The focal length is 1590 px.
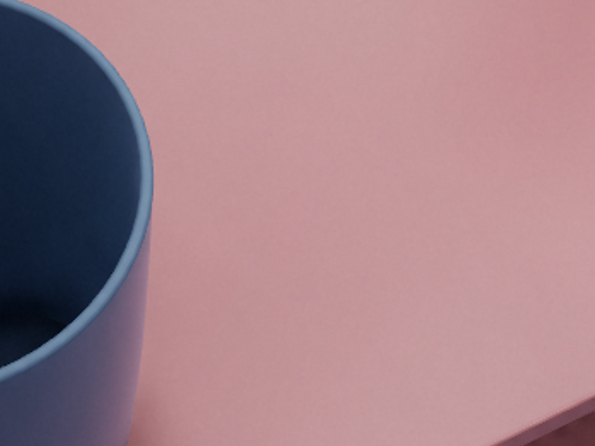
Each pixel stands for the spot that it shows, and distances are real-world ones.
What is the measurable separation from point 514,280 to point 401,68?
0.218 feet

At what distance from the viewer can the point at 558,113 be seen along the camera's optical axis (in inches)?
16.42

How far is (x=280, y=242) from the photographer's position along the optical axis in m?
0.398

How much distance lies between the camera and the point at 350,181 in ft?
1.334

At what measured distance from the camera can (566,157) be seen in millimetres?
411

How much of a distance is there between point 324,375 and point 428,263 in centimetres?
4.0

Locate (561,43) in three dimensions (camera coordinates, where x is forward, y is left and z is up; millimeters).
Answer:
(427, -71, 48)

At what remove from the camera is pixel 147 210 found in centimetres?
27.0

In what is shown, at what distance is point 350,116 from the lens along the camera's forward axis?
0.415 m

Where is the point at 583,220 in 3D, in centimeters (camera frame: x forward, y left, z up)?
(40.3, -7.3, 0.1)

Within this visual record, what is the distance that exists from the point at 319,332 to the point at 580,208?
0.075m

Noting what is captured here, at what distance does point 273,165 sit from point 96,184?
0.094 m

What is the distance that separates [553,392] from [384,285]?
0.049 m

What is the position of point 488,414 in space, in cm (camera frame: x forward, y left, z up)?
(37.9, -4.6, -4.6)

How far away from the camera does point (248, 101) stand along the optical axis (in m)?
0.416

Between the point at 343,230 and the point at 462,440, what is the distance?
0.062 m

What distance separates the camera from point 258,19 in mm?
428

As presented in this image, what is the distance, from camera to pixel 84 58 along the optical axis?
0.285 m
